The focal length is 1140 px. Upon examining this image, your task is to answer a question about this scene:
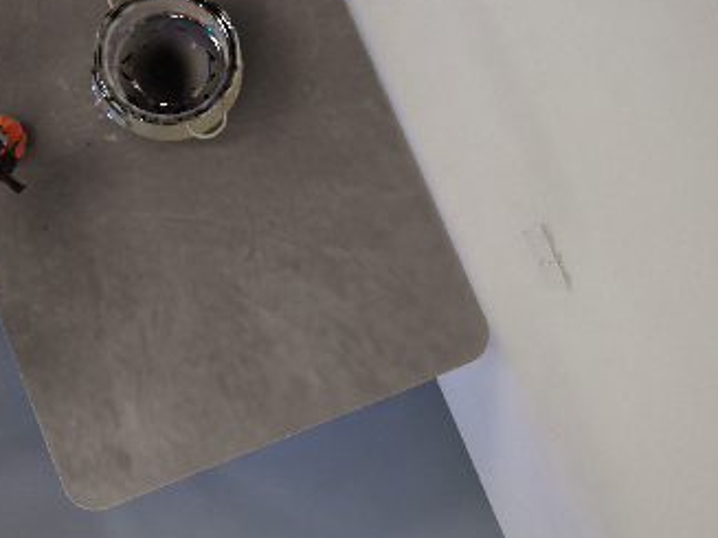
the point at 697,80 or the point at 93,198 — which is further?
the point at 93,198

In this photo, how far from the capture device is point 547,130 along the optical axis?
133.0 cm

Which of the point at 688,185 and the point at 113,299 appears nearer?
the point at 688,185

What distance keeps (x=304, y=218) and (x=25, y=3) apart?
0.619 meters

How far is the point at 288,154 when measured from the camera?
1.977 metres

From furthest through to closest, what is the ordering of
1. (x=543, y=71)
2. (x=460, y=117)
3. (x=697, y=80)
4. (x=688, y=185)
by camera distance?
(x=460, y=117), (x=543, y=71), (x=688, y=185), (x=697, y=80)

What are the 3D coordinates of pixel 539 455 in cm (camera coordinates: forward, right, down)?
(204.9, 31.6, 32.8)

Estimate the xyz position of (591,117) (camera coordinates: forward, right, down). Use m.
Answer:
(1.191, 0.241, -0.157)

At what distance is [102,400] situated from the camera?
75.08 inches

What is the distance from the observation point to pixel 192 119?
1.826 metres

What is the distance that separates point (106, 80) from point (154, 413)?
565 mm

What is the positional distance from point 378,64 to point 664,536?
2.995 ft

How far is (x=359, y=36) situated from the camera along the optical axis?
2008 mm

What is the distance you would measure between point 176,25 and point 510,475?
113.1cm

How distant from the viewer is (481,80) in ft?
4.862

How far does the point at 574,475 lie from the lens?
187.1 cm

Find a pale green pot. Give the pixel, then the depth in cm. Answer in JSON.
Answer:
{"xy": [150, 34], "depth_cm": 191.9}

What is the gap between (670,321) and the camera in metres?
1.221
